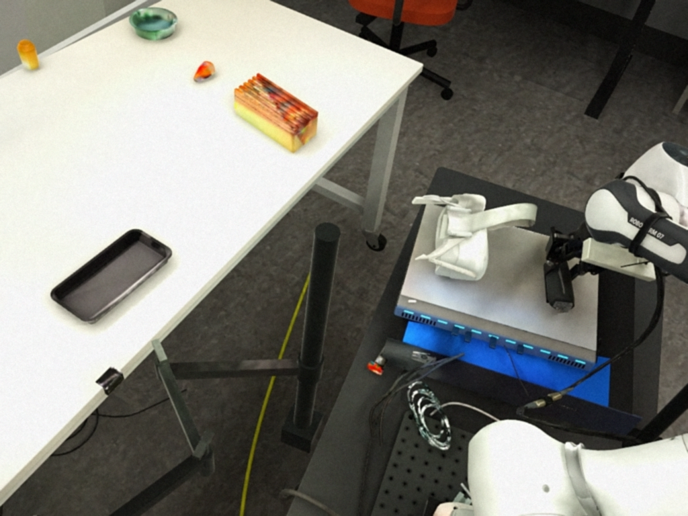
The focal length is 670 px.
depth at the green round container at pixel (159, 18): 2.01 m
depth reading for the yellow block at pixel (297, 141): 1.67 m
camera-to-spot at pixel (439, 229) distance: 1.37 m
